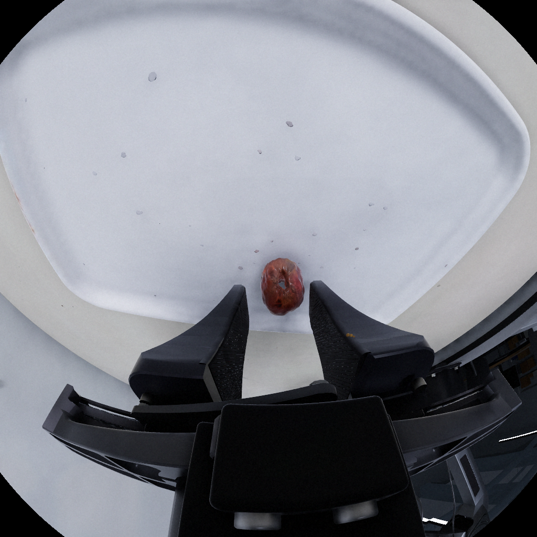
Q: Give the horizontal offset in the image from the fingertips to the surface at <454, 300>. In centimetres, please. Answer in JSON. Count right as positive.
A: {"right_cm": 18.1}
Q: How far do the fingertips need to slide left or right to match up with the surface at <411, 316>? In centimetres, please. Answer in JSON. Use signs: + is right.
A: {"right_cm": 13.6}
Q: how far the surface at <461, 276> from gripper fingers
In centimetres, please. Answer in JSON.
A: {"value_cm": 15.8}
